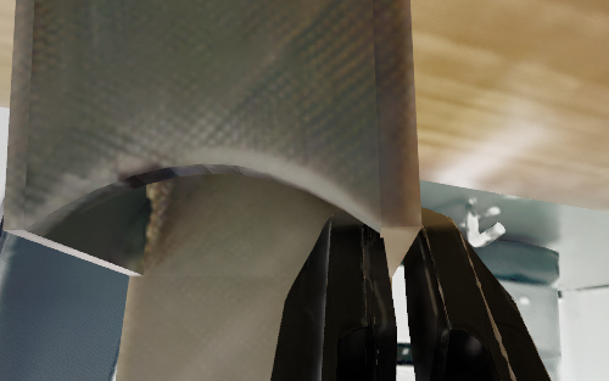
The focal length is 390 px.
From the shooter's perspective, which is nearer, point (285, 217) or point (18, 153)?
point (18, 153)

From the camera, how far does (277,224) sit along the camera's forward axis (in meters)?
0.12

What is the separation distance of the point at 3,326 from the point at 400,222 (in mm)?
1204

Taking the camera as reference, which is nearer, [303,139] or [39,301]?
[303,139]

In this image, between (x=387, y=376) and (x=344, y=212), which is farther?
(x=344, y=212)

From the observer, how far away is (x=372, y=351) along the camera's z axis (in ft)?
0.19

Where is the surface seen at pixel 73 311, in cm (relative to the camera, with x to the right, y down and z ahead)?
(-58.4, 30.7, 101.9)

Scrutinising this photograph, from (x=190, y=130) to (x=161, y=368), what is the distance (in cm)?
7.5

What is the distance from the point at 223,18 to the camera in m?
0.08

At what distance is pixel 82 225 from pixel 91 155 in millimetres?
24

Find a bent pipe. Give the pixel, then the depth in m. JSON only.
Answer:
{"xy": [470, 224], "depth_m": 1.494}

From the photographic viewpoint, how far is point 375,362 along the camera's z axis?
59 mm

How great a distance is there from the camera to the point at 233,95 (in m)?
0.08

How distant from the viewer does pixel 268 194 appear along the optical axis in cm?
11.9

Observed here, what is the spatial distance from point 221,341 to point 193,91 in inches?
2.81

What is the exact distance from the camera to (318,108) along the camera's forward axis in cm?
7.3

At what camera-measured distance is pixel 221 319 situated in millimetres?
114

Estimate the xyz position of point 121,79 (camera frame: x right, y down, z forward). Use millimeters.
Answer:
(-37, -23, 83)
